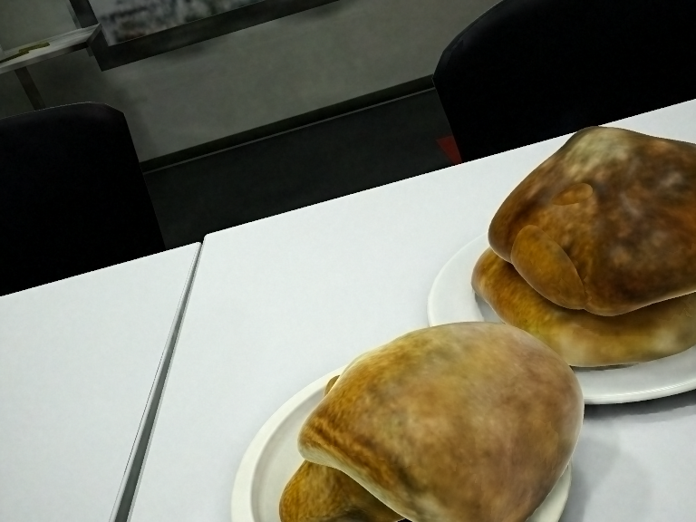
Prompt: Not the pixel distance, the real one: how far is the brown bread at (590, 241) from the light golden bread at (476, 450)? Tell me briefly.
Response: approx 12.3 centimetres

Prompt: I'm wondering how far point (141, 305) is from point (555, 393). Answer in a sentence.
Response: The distance is about 35.9 centimetres.

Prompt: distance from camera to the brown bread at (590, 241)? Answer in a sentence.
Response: That's 30.3 centimetres.

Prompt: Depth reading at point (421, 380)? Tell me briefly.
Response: Roughly 23.6 centimetres.

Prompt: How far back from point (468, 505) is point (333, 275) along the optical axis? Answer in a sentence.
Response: My estimate is 26.0 centimetres.

